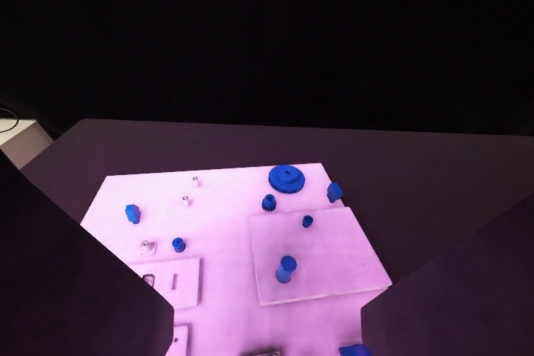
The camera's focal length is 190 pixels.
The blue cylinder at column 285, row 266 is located 12.7 centimeters from the end effector's fingertips.
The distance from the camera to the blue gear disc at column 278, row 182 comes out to 32.1 centimeters.
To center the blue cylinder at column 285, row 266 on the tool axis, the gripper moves 2.7 centimeters right and 2.4 centimeters down.
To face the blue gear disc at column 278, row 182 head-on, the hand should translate 3.6 centimeters right and 6.7 centimeters up.
